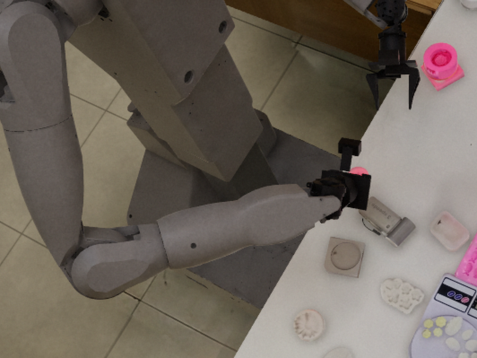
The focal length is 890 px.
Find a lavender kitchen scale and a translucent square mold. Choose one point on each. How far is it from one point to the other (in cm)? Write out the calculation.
Lavender kitchen scale: pixel (429, 355), depth ≈ 177.5 cm
Translucent square mold: pixel (442, 225), depth ≈ 189.2 cm
Gap across the image ≈ 25.7 cm
Depth gap = 189.2 − 177.5 = 11.7 cm
Total distance = √(gap across the image² + depth gap²) = √(25.7² + 11.7²) = 28.2 cm
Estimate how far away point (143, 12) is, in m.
1.46
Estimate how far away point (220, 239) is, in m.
1.61
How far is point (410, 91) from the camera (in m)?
1.93
